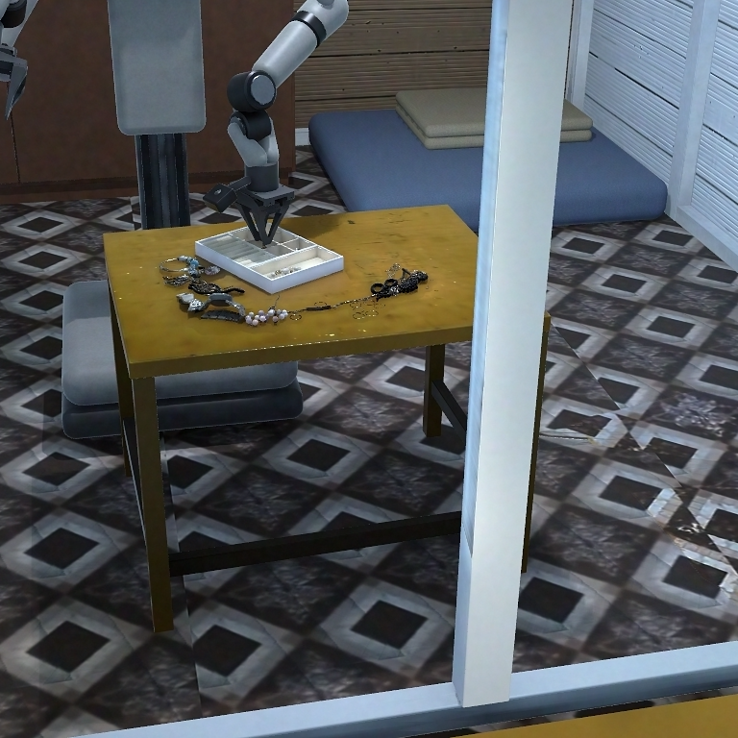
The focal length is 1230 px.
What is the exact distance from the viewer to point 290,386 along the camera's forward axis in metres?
2.546

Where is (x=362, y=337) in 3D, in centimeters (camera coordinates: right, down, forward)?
(-0.9, -4.7, 186.5)

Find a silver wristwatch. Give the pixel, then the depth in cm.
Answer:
[195,304], 192.2 cm

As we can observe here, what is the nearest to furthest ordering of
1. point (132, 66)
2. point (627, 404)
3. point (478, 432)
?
1. point (478, 432)
2. point (132, 66)
3. point (627, 404)

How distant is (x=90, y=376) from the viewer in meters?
2.426

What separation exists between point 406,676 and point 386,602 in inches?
7.30

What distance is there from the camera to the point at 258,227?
2080 millimetres

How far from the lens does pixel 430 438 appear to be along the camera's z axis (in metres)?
2.580

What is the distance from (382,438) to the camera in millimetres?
2577

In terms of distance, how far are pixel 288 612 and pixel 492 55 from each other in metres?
1.062

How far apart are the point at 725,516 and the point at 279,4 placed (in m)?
2.088

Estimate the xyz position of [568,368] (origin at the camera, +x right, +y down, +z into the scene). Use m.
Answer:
(0.465, -0.001, 2.869)

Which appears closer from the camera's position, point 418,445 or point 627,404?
point 418,445

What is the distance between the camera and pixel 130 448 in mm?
2270

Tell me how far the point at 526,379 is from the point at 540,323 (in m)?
0.079

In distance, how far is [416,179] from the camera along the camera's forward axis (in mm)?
3636

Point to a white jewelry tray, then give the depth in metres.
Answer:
[316, 258], 2.122 metres

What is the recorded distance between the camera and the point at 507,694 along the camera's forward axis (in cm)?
181.7

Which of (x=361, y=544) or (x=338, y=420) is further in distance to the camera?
(x=338, y=420)
